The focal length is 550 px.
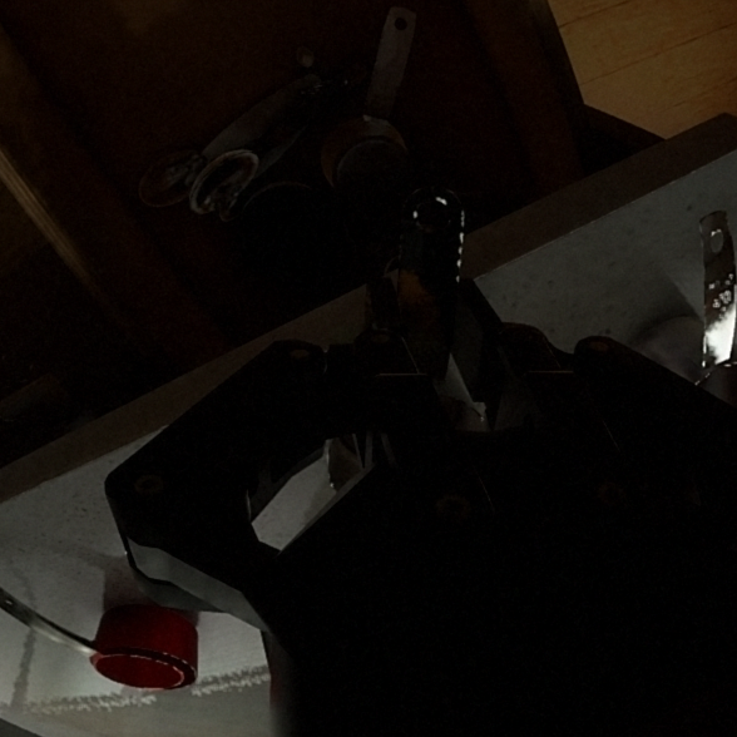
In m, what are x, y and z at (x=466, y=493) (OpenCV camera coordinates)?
(0.014, 0.018, 0.077)

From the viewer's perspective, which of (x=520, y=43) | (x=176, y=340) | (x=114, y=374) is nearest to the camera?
(x=520, y=43)

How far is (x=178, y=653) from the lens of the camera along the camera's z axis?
300 millimetres

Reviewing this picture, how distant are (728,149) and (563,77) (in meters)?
0.086

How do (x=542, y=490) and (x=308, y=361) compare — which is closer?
(x=542, y=490)

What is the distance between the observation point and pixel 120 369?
1.094 feet

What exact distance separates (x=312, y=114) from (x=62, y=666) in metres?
0.474

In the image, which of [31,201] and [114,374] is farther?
[114,374]

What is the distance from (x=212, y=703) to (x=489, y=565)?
498 millimetres

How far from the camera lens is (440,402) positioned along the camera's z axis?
97mm

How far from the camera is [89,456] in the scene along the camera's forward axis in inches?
9.53

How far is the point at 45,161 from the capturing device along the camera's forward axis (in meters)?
0.236

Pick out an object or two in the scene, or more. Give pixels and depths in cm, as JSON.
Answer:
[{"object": "metal measuring cup", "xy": [380, 159], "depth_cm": 29.5}]

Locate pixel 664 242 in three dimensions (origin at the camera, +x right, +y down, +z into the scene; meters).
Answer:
(0.132, -0.053, 0.216)

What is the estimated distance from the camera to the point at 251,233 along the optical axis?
0.343 meters

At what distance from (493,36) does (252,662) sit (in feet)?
1.527

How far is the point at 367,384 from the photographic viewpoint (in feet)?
0.358

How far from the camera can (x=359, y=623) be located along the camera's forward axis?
0.065 metres
